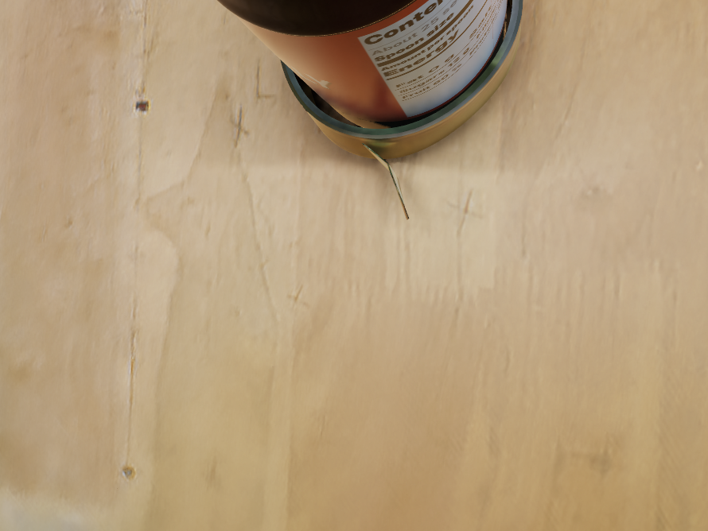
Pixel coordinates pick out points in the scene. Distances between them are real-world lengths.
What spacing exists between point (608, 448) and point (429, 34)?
0.490 feet

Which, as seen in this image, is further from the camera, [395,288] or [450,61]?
[395,288]

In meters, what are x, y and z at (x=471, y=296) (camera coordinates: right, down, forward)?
(0.043, 0.012, 0.200)

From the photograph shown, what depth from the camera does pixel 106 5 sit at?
0.24m

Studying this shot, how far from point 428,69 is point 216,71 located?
0.382ft

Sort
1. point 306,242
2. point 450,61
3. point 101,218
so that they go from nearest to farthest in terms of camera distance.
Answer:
point 450,61
point 306,242
point 101,218

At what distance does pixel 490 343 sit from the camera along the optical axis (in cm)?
19.9

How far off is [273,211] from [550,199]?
106 millimetres

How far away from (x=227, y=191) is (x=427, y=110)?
0.305ft

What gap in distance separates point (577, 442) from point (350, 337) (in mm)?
89

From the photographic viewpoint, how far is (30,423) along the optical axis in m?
0.25

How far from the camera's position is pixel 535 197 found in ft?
0.64

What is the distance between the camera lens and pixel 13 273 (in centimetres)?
25.5

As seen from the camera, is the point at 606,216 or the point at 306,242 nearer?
the point at 606,216

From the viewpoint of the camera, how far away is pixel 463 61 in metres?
0.15

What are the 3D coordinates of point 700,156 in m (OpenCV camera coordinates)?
(0.114, -0.036, 0.181)

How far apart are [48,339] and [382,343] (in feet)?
0.51

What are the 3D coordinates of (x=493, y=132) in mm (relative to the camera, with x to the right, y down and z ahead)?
(50, -48, 199)

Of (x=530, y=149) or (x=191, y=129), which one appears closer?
(x=530, y=149)

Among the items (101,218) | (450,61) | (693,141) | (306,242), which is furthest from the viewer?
(101,218)

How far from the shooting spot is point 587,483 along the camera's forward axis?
190 mm

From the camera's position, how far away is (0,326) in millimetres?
257

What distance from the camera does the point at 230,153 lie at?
22.6 cm
